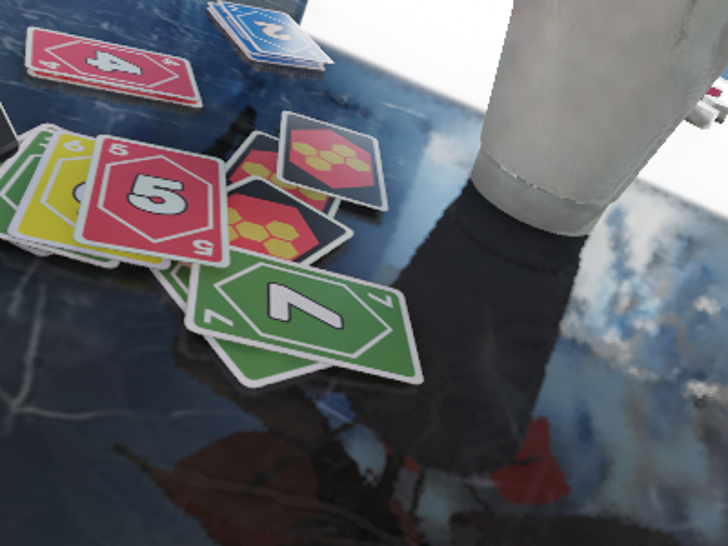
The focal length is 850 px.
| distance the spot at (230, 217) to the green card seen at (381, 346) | 0.087 m |
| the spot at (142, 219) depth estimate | 0.318 m |
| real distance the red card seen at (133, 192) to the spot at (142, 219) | 0.020 m |
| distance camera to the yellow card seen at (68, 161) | 0.337 m |
